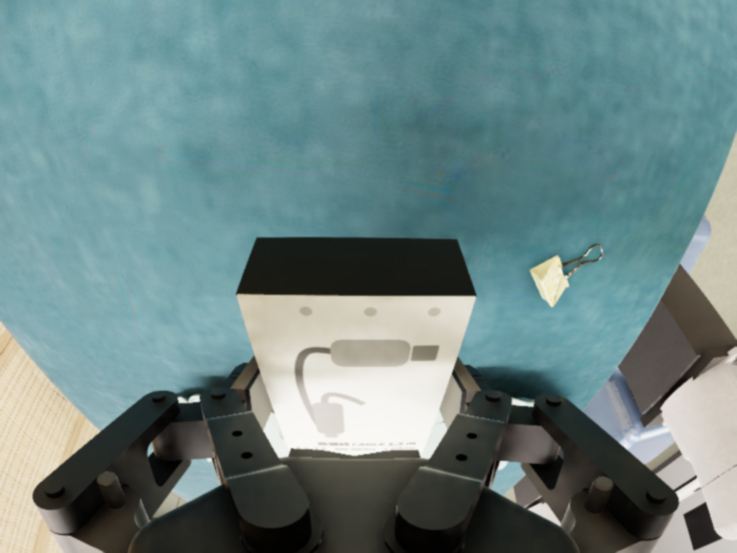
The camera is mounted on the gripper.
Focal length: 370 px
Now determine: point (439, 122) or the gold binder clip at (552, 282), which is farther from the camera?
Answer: gold binder clip at (552, 282)
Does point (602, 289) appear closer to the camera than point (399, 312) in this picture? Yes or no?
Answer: no
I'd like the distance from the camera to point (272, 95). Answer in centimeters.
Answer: 16
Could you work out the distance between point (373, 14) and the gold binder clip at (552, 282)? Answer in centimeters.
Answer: 20
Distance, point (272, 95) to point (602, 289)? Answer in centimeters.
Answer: 27
